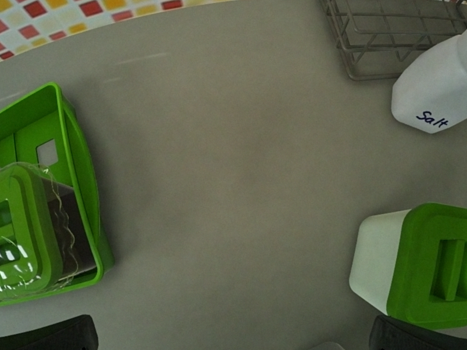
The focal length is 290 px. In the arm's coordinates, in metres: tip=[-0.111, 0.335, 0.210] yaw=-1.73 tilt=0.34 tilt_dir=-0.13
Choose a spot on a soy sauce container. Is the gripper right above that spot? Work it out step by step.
Soy sauce container: at (28, 213)
Going straight down, the gripper lands at: (234, 275)
Offset right in the picture ≈ -0.105 m
Offset up in the picture ≈ 0.040 m
Picture right, in the arm's axes = (cos(yaw), sin(yaw)) = (cos(-1.73), sin(-1.73)) = (-0.159, -0.987)
Picture up, in the arm's axes = (-sin(yaw), cos(yaw)) = (0.987, -0.159)
Move = offset right × picture right + offset up × picture up = -0.105 × (-0.159, -0.987) + 0.040 × (0.987, -0.159) = (0.056, 0.097) m
Target = tip + move = (-0.111, 0.335) + (0.056, 0.097) = (-0.055, 0.432) m
Length of the move = √(0.056² + 0.097²) = 0.112 m
Lined up (within 0.02 m)? 0.112 ≥ 0.02, so no
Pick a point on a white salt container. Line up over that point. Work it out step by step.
White salt container: at (378, 274)
Going straight down, the gripper lands at: (234, 275)
Offset right in the picture ≈ 0.087 m
Offset up in the picture ≈ 0.004 m
Picture right, in the arm's axes = (cos(yaw), sin(yaw)) = (cos(-1.73), sin(-1.73)) = (-0.159, -0.987)
Picture up, in the arm's axes = (-sin(yaw), cos(yaw)) = (0.987, -0.159)
Move = offset right × picture right + offset up × picture up = 0.087 × (-0.159, -0.987) + 0.004 × (0.987, -0.159) = (-0.010, -0.087) m
Target = tip + move = (-0.111, 0.335) + (-0.010, -0.087) = (-0.121, 0.248) m
Length of the move = √((-0.010)² + (-0.087)²) = 0.088 m
Already lined up (within 0.02 m)? 0.088 ≥ 0.02, so no
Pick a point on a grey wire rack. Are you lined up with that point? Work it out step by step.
Grey wire rack: at (350, 75)
Going straight down, the gripper lands at: (234, 275)
Offset right in the picture ≈ 0.101 m
Offset up in the picture ≈ 0.158 m
Picture right, in the arm's axes = (cos(yaw), sin(yaw)) = (cos(-1.73), sin(-1.73)) = (-0.159, -0.987)
Picture up, in the arm's axes = (-sin(yaw), cos(yaw)) = (0.987, -0.159)
Move = offset right × picture right + offset up × picture up = 0.101 × (-0.159, -0.987) + 0.158 × (0.987, -0.159) = (0.140, -0.125) m
Target = tip + move = (-0.111, 0.335) + (0.140, -0.125) = (0.029, 0.210) m
Length of the move = √(0.140² + (-0.125)²) = 0.188 m
Lined up (within 0.02 m)? 0.188 ≥ 0.02, so no
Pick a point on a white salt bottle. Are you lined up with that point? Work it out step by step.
White salt bottle: at (430, 83)
Going straight down, the gripper lands at: (234, 275)
Offset right in the picture ≈ 0.137 m
Offset up in the picture ≈ 0.125 m
Picture right, in the arm's axes = (cos(yaw), sin(yaw)) = (cos(-1.73), sin(-1.73)) = (-0.159, -0.987)
Picture up, in the arm's axes = (-sin(yaw), cos(yaw)) = (0.987, -0.159)
Move = offset right × picture right + offset up × picture up = 0.137 × (-0.159, -0.987) + 0.125 × (0.987, -0.159) = (0.102, -0.155) m
Target = tip + move = (-0.111, 0.335) + (0.102, -0.155) = (-0.009, 0.180) m
Length of the move = √(0.102² + (-0.155)²) = 0.186 m
Lined up (within 0.02 m)? 0.186 ≥ 0.02, so no
